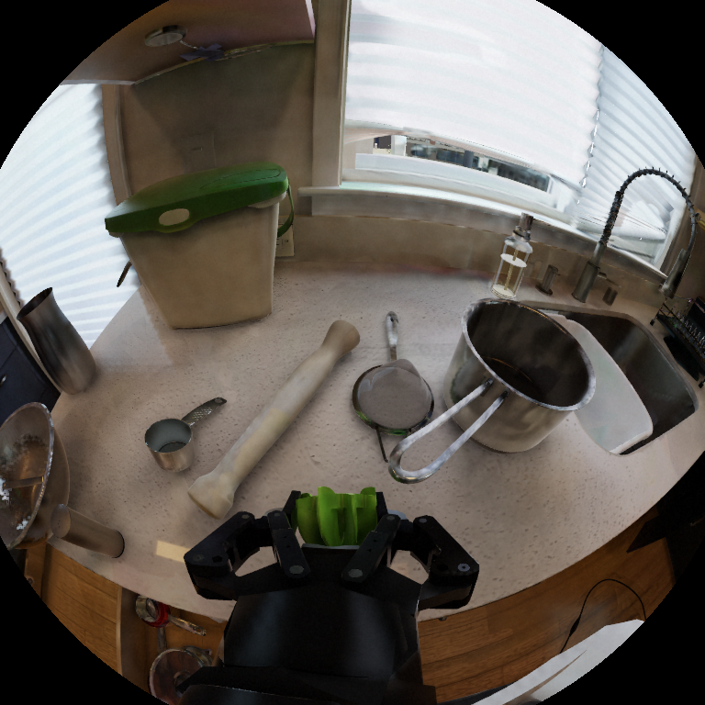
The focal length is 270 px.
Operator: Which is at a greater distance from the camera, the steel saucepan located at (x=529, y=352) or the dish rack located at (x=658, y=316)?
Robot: The farther one is the dish rack.
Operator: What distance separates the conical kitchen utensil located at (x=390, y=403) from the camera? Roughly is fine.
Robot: 0.28 m, roughly.
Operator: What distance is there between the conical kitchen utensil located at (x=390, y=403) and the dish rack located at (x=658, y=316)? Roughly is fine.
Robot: Looks like 1.09 m.
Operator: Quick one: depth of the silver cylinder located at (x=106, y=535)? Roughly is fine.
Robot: Approximately 0.14 m.
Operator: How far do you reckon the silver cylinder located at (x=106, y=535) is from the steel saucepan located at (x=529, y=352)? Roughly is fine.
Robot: About 0.54 m, straight-line.
